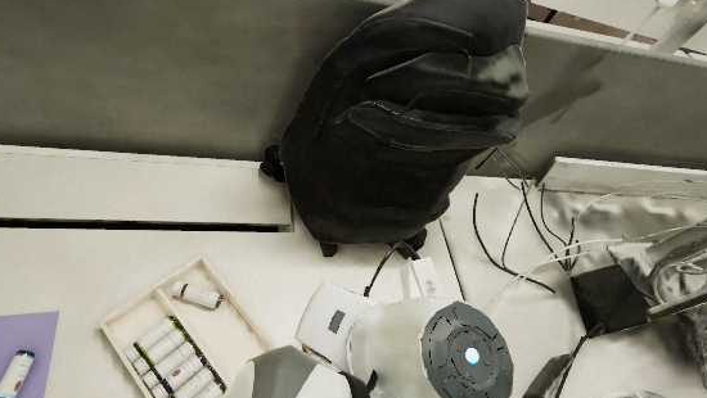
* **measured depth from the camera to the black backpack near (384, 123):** 23.2 inches
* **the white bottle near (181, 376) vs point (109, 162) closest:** the white bottle near (181, 376)
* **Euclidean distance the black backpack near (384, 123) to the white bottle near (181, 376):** 18.5 inches
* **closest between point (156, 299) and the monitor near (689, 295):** point (156, 299)
